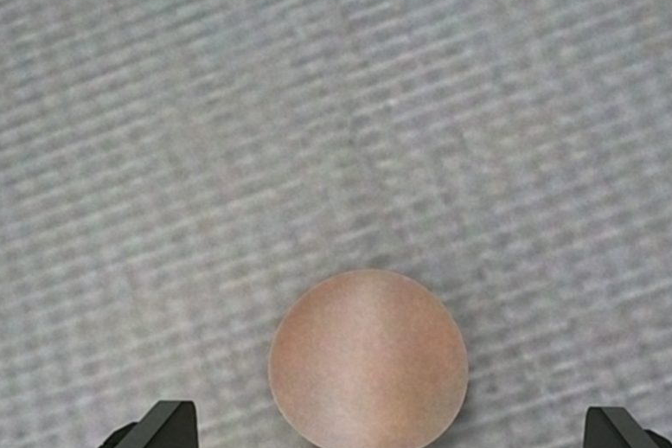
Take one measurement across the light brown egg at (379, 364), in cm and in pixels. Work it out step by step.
Actual size ≈ 6.0 cm
Opposite edges: (268, 364), (467, 364)
Size in the image = 467 - 268 = 199 px
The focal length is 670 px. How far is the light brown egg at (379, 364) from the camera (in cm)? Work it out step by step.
Distance = focal length × actual size / size in the image = 670 × 6.0 / 199 = 20.2 cm
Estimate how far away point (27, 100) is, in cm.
28.5
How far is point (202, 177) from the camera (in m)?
0.271
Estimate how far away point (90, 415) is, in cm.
26.4
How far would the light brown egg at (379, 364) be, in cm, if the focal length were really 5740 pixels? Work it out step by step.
Distance = focal length × actual size / size in the image = 5740 × 6.0 / 199 = 173.1 cm
